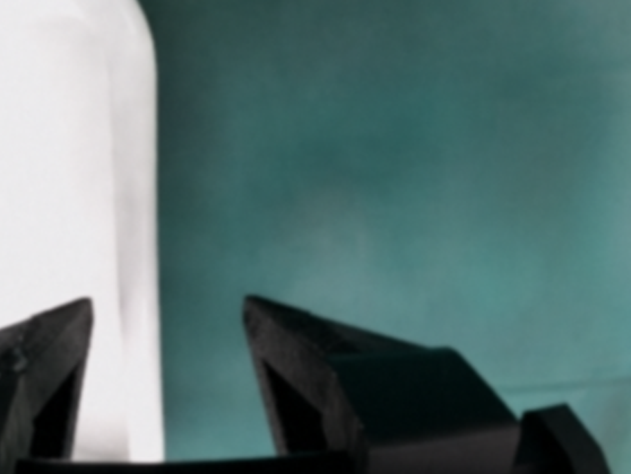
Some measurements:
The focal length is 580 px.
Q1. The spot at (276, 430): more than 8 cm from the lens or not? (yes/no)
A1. yes

